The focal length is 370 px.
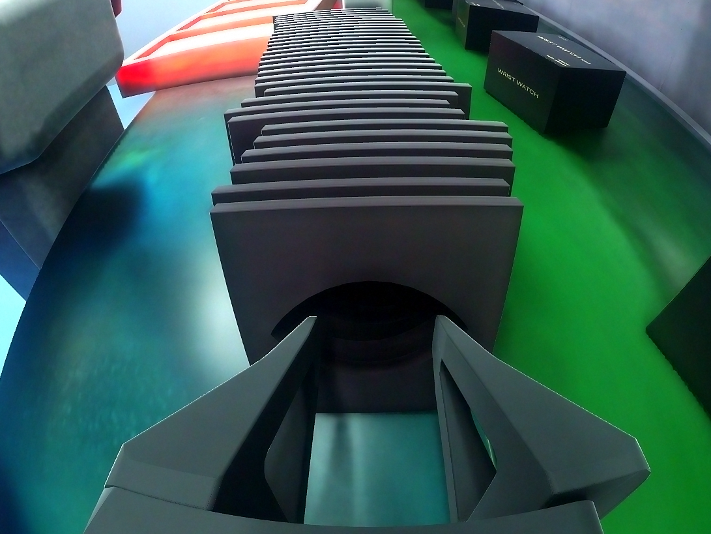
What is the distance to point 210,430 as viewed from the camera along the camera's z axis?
0.05m

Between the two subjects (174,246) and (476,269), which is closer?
(476,269)

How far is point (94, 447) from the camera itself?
0.13 metres

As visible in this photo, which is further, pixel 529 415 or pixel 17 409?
pixel 17 409

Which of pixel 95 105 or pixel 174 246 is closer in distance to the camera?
pixel 174 246

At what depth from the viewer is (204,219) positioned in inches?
8.80

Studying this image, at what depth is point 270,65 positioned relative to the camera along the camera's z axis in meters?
0.17

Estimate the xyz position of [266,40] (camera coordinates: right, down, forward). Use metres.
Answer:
(-0.101, -0.249, 0.344)

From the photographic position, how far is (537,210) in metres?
0.22

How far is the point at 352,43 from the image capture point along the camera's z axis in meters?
0.18

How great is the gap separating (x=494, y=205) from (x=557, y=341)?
0.343 ft

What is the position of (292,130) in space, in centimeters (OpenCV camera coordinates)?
(-2.3, -4.8, 12.2)

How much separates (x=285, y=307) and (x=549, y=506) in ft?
0.31

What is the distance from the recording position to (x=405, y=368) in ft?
0.42

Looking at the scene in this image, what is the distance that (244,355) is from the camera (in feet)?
0.54

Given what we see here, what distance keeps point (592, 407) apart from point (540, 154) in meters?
0.20

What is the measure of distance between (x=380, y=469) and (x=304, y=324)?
72mm
